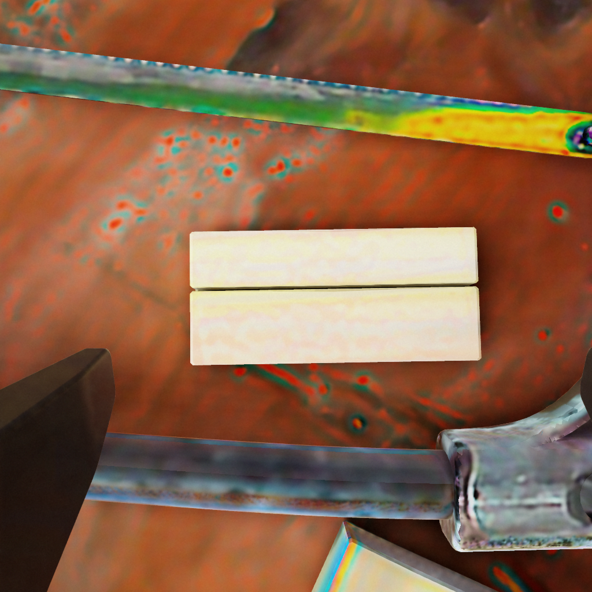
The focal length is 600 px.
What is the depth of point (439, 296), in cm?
15.2
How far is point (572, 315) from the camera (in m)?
0.17
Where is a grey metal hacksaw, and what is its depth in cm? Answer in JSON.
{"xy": [492, 509], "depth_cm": 14.0}
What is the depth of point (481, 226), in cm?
17.2
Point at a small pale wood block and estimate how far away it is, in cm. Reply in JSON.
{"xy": [266, 292], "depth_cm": 15.2}
